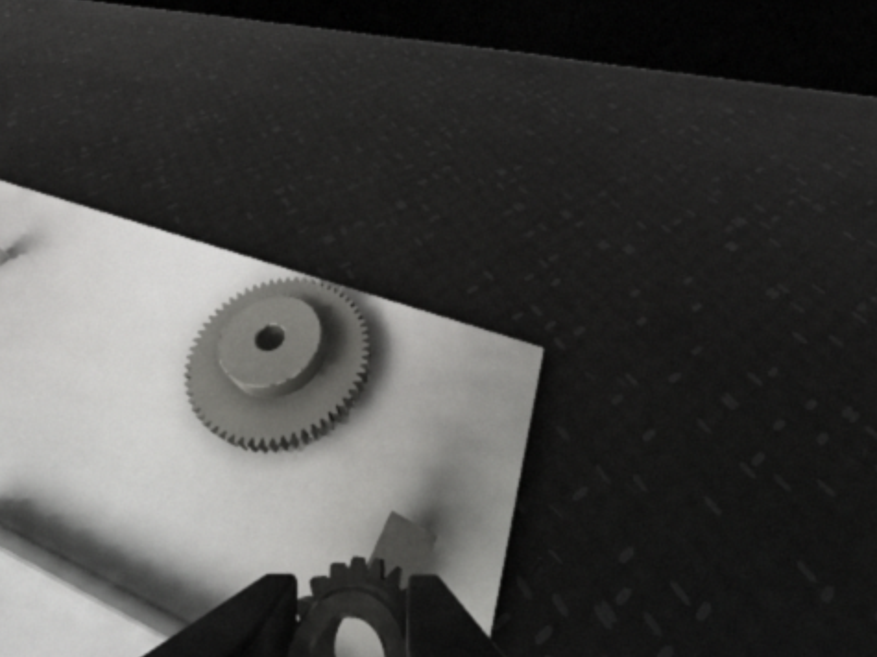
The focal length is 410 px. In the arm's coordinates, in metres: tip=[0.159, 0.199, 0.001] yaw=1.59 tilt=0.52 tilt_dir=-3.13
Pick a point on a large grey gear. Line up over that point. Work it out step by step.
Large grey gear: pixel (294, 329)
Where the gripper would land: (370, 598)
Gap right in the image ≈ -0.030 m
Gap up in the image ≈ 0.070 m
Image right, in the arm's axes = (cos(yaw), sin(yaw)) = (cos(1.59), sin(1.59)) = (-0.019, 1.000)
Image up, in the arm's axes = (-sin(yaw), cos(yaw)) = (-1.000, -0.019)
Move = gap right * image right + gap up * image up = -0.030 * (-0.019, 1.000) + 0.070 * (-1.000, -0.019) = (-0.069, -0.031) m
Goal = tip + move = (0.159, 0.199) + (-0.069, -0.031) = (0.090, 0.168) m
Length of the move = sqrt((-0.069)^2 + (-0.031)^2) = 0.076 m
Lined up to begin with (within 0.02 m)? 0.076 >= 0.02, so no
